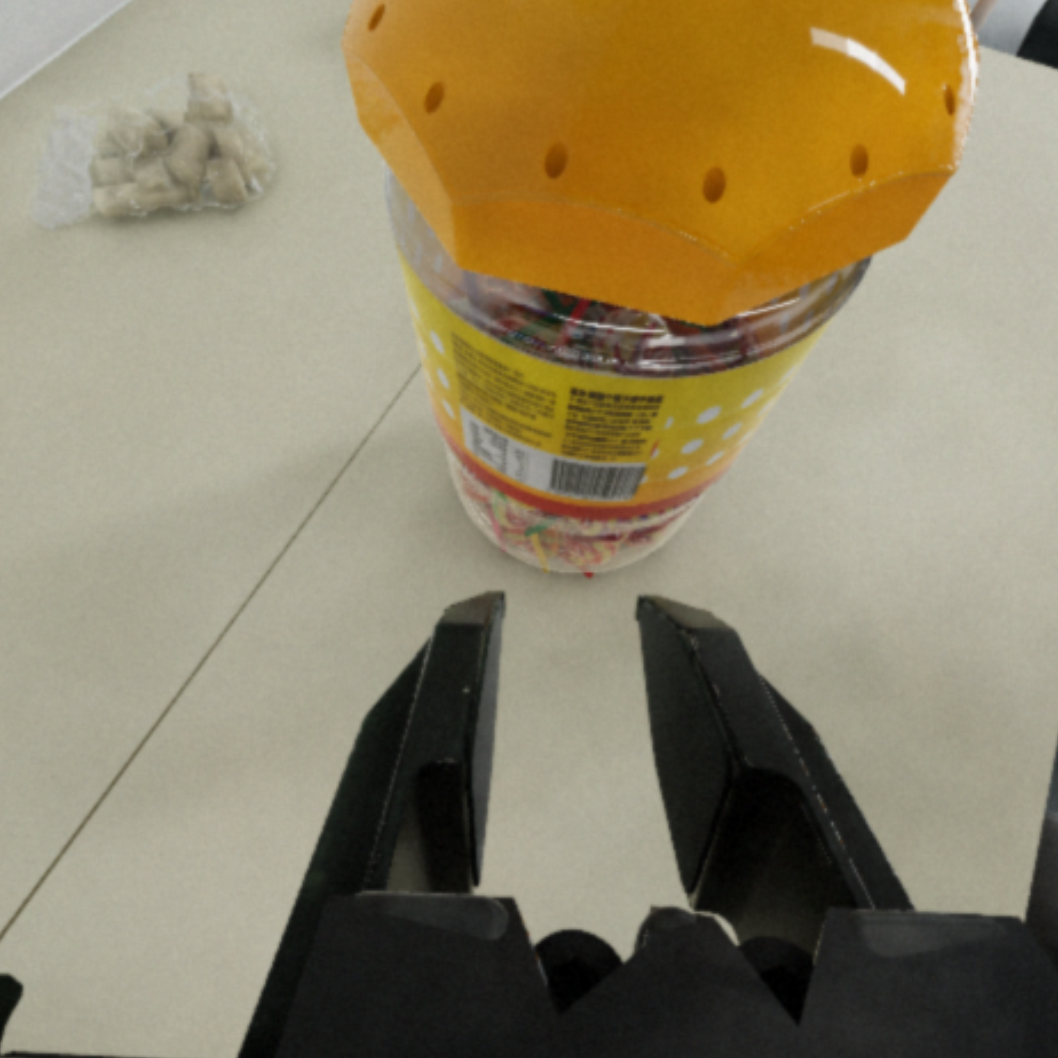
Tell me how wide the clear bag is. 8.0 centimeters
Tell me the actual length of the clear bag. 16.3 centimeters
